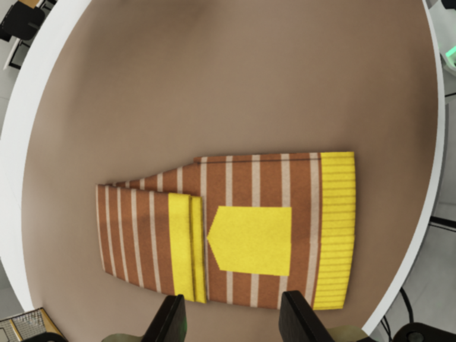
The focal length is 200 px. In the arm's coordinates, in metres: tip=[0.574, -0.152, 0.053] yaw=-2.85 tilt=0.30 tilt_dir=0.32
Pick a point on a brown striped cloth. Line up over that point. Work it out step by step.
Brown striped cloth: pixel (261, 223)
Spot straight below the gripper: (264, 244)
Gap right in the picture ≈ -0.003 m
Gap up in the picture ≈ 0.020 m
Picture right, in the arm's axes = (cos(yaw), sin(yaw)) = (cos(-2.85), sin(-2.85)) = (-0.958, -0.287)
Picture up, in the arm's axes = (-sin(yaw), cos(yaw)) = (0.287, -0.958)
Move = gap right × picture right + gap up × picture up = -0.003 × (-0.958, -0.287) + 0.020 × (0.287, -0.958) = (0.009, -0.018) m
Goal = tip + move = (0.574, -0.152) + (0.009, -0.018) = (0.583, -0.170) m
Distance to move = √(0.009² + (-0.018)²) = 0.02012 m
Lined up already (within 0.02 m)? 0.02012 ≥ 0.02, so no
